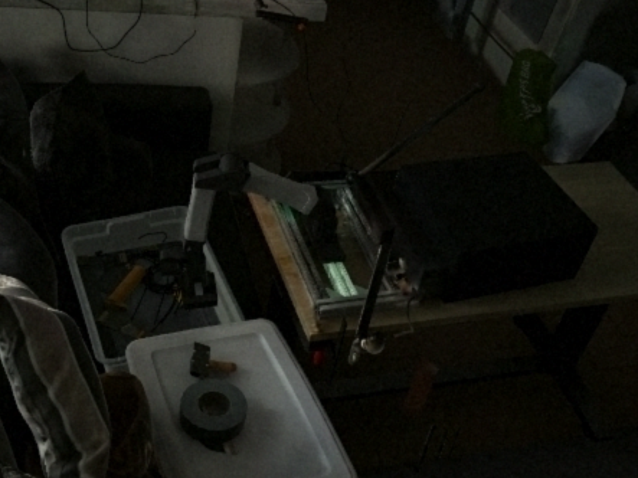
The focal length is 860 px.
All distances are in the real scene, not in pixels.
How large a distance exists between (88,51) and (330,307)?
141.4 centimetres

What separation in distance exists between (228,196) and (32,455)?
1267 mm

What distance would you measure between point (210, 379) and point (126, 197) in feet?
2.807

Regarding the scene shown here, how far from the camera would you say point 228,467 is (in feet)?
6.246

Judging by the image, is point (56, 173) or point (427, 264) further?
point (56, 173)

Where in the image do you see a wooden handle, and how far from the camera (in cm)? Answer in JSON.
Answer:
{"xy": [114, 300], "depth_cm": 241.1}

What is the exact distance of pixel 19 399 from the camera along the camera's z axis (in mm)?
1547

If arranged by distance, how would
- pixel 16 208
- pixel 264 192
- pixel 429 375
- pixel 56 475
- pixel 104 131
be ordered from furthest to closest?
1. pixel 104 131
2. pixel 16 208
3. pixel 264 192
4. pixel 429 375
5. pixel 56 475

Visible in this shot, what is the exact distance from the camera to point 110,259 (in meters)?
2.564

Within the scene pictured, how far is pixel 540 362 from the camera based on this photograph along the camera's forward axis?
3.069m

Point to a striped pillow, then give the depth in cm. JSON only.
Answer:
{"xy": [74, 471], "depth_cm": 158.7}

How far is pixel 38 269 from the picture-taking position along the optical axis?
83.68 inches

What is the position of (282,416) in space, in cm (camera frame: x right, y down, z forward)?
(-8.6, 42.6, 204.9)

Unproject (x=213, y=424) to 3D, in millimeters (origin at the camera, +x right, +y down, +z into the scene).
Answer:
(-237, 418, 1927)

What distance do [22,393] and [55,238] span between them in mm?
1145

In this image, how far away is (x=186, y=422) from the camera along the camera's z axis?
6.342 ft

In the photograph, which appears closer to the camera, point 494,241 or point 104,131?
point 494,241

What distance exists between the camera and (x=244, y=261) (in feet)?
8.831

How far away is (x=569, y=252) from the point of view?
2.324 m
